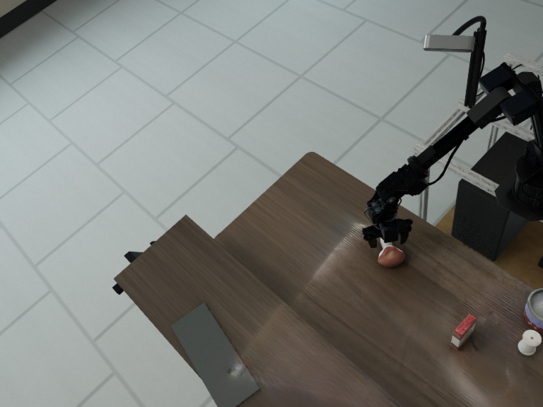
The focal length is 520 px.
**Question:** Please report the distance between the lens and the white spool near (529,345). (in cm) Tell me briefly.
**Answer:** Looks like 91.3 cm.

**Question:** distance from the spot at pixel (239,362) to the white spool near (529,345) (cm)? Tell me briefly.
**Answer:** Roughly 51.1 cm in a straight line.

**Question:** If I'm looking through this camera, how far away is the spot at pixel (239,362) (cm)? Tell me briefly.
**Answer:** 90.8 cm.

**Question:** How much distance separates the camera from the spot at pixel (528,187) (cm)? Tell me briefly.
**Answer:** Estimated at 105.6 cm.

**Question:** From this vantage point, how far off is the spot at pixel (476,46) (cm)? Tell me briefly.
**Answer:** 116.9 cm from the camera.

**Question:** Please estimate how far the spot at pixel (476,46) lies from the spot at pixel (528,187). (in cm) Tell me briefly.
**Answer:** About 34.5 cm, straight-line.

